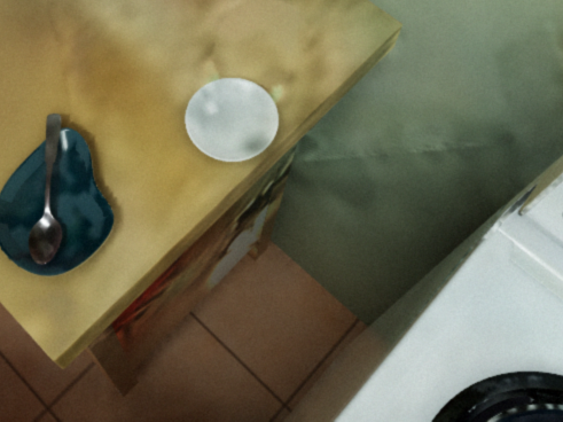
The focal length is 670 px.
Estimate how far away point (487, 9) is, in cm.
66.8
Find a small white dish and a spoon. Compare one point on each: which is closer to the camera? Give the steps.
Small white dish: at (244, 107), depth ≈ 71.5 cm
Spoon: at (44, 244), depth ≈ 63.8 cm
Compare the depths: 63.8 < 71.5
Closer: spoon
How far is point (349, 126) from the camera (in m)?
1.00
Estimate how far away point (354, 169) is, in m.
1.08
